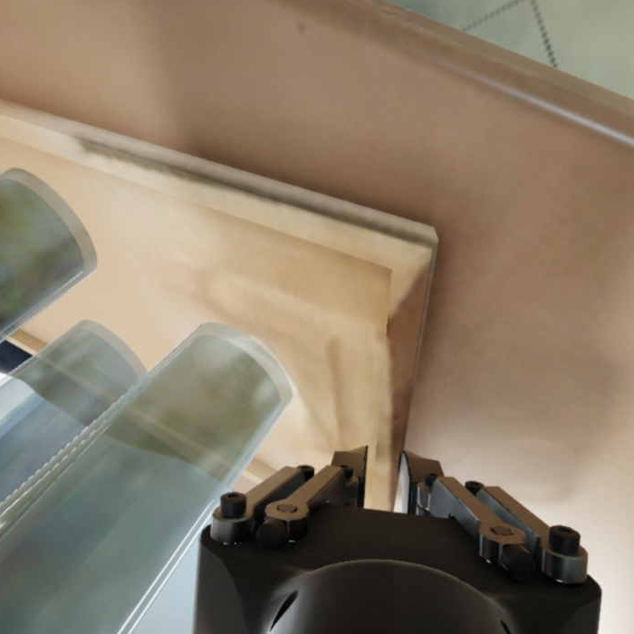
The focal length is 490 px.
Prompt: is the surface at (138, 228) nearer to camera compared to the surface at (231, 619)
Return a boolean.
Response: false

Prompt: closer one? the surface at (383, 479) / the surface at (474, 591)
Response: The surface at (474, 591).

Prompt: closer to camera: the surface at (120, 332) or the surface at (237, 275)?
Response: The surface at (237, 275), it seems.

Prompt: camera to the surface at (161, 334) distance pls
Response: The depth is 280 millimeters.

Prompt: How far would I have to move to get from the surface at (231, 619) to the surface at (120, 332) in a straight line?
Response: About 234 millimeters, straight-line.

